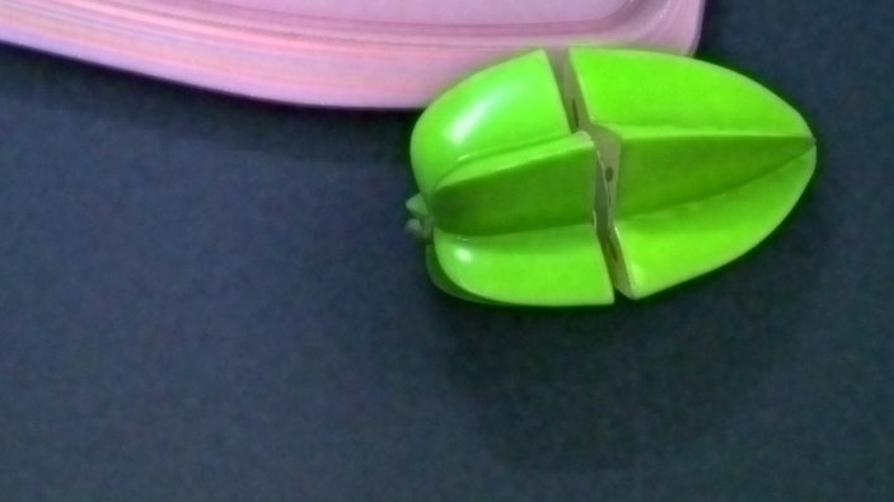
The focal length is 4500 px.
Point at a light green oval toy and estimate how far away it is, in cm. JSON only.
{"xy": [509, 159], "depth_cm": 80.6}
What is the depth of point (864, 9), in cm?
86.3
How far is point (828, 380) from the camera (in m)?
0.839
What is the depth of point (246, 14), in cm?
86.4
